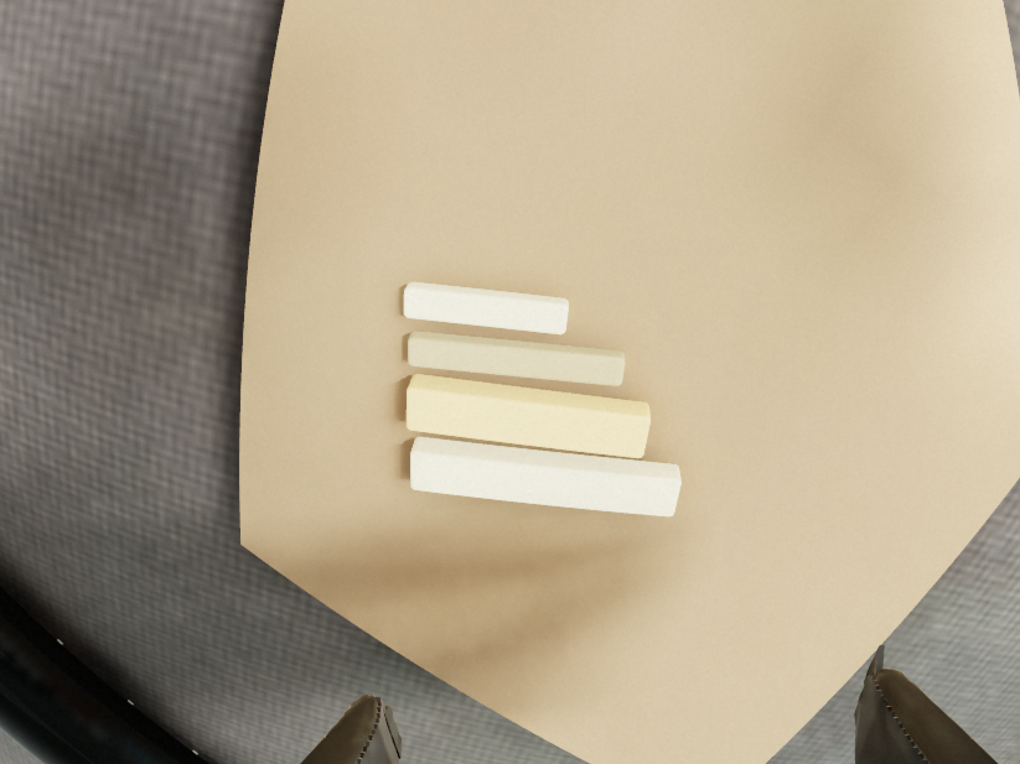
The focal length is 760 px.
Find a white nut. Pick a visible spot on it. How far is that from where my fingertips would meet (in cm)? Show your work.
Where the fingertips would meet: pixel (628, 721), depth ≈ 9.4 cm
White nut: pixel (589, 484), depth ≈ 12.4 cm
Ahead = object depth - fingertip depth = 12.4 - 9.4 = 3.0 cm
Right of the fingertips ≈ -0.6 cm
Down from the fingertips ≈ -2.8 cm
Distance = sqrt(ahead^2 + right^2 + down^2) = sqrt(3.0^2 + (-0.6)^2 + (-2.8)^2) = 4.1 cm
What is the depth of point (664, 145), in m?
0.103
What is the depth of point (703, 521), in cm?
13.5
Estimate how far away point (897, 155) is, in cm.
10.3
